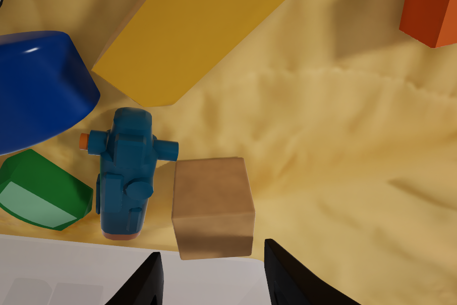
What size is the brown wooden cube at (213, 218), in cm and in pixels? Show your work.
Real size ≈ 4.0 cm
Edges: (209, 159), (216, 257)
Size in pixels = √((216 − 209)² + (257 − 159)²) = 98 px
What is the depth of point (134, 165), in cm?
9.3
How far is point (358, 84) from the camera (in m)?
0.097
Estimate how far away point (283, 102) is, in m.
0.101
